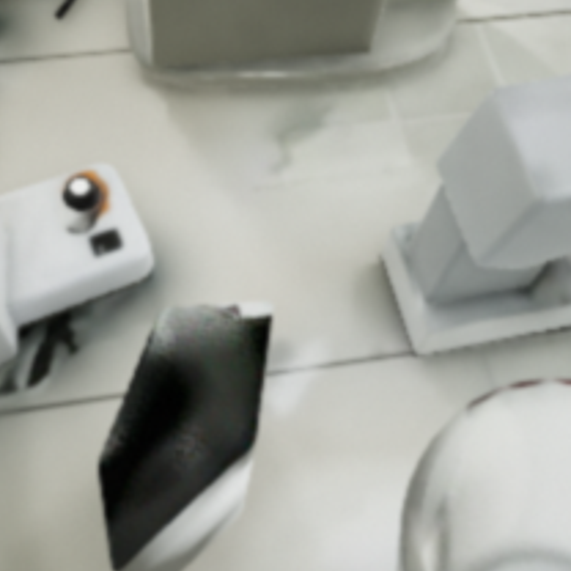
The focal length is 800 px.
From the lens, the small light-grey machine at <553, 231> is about 43.1 cm away.
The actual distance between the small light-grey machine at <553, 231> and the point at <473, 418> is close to 14.1 cm.
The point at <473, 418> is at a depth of 33.8 cm.
